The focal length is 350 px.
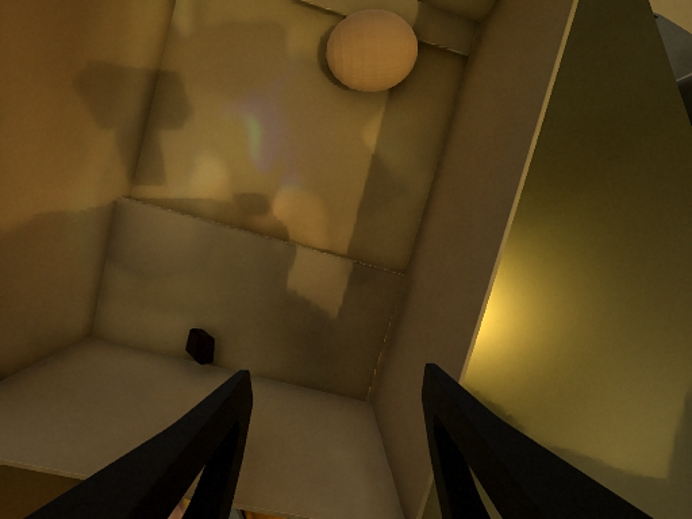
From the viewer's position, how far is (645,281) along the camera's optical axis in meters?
0.304

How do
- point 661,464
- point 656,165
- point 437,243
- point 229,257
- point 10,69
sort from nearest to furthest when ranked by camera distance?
point 10,69 → point 437,243 → point 229,257 → point 656,165 → point 661,464

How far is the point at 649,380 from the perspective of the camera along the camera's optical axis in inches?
12.26

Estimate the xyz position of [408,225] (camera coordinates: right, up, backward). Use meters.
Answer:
(0.046, 0.025, -0.257)

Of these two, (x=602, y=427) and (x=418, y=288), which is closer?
(x=418, y=288)

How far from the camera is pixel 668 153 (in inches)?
11.65

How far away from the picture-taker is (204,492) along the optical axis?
0.293 feet

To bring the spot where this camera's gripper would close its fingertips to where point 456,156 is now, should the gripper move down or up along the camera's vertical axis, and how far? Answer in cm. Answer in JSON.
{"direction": "up", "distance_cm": 10.4}

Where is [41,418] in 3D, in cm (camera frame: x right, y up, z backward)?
(-14.3, -7.5, -16.5)

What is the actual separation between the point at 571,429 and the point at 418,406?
0.725 feet

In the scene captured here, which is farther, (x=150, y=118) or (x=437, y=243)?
(x=150, y=118)

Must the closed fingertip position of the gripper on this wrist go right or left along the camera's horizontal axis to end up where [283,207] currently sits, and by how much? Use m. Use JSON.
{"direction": "left", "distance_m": 0.042}

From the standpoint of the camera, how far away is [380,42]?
0.211 meters

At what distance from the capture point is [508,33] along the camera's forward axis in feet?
0.617

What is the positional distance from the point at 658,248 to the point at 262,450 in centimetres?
35.2

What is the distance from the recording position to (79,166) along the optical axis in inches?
7.67

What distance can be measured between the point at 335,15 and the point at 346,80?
0.055 m

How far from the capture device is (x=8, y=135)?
0.497 feet

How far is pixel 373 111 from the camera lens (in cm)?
24.9

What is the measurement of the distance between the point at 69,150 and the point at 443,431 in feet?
0.724

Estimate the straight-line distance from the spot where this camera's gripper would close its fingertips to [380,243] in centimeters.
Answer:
15.6

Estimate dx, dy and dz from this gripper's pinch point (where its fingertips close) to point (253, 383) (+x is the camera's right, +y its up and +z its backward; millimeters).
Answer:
(-62, -47, -133)

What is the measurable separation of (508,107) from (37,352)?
0.937 ft

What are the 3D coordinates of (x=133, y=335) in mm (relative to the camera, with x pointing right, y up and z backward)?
(-149, -54, -246)

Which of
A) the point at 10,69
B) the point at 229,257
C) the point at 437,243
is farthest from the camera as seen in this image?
the point at 229,257

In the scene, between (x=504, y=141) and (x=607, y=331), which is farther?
(x=607, y=331)

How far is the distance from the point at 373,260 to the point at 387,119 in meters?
0.101
